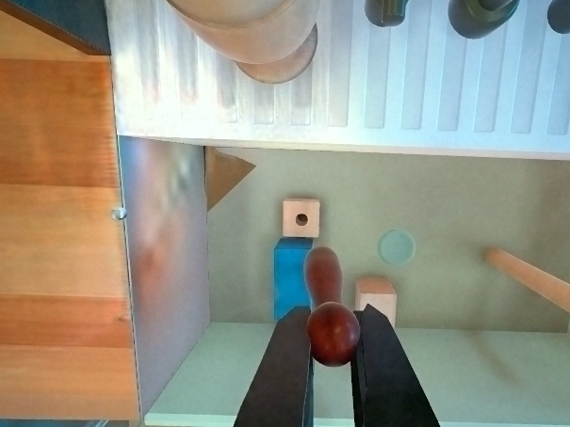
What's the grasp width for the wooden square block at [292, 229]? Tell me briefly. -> The wooden square block at [292, 229]: about 3.0 centimeters.
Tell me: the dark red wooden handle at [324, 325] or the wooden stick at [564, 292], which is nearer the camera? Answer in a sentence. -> That would be the dark red wooden handle.
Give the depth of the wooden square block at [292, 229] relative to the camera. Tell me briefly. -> Somewhere near 21.5 centimeters.
